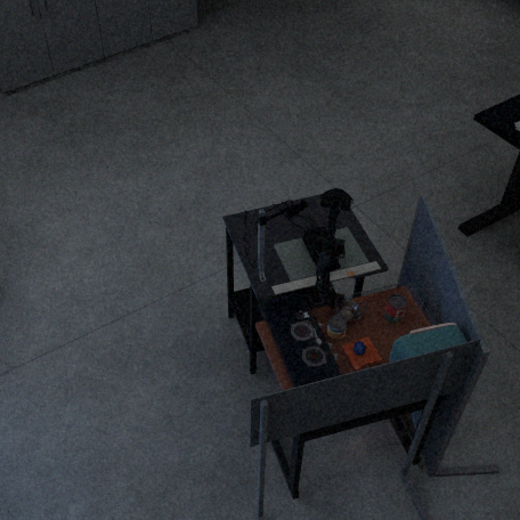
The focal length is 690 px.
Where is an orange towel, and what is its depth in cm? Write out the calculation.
Location: (370, 358)
Opposite edges: (349, 358), (375, 347)
Apparent span = √((375 − 349)² + (358 − 347)²) = 28 px
Physical span ≈ 10.3 cm
Depth = focal length × physical span ÷ apparent span = 690 × 10.3 ÷ 28 = 253.8 cm
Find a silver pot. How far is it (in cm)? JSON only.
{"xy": [356, 311], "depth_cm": 251.1}
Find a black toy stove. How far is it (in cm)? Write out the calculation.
Location: (297, 346)
Opposite edges: (278, 348), (321, 329)
Apparent span = √((321 − 278)² + (348 − 329)²) = 47 px
Physical span ≈ 17.1 cm
Depth = focal length × physical span ÷ apparent span = 690 × 17.1 ÷ 47 = 251.0 cm
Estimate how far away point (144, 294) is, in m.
3.53
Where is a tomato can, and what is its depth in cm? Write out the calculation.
Location: (395, 306)
Opposite edges: (391, 321), (399, 295)
Apparent span = √((399 − 391)² + (321 − 295)²) = 27 px
Physical span ≈ 9.8 cm
Depth = focal length × physical span ÷ apparent span = 690 × 9.8 ÷ 27 = 250.4 cm
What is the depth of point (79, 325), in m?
3.42
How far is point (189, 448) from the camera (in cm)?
292.5
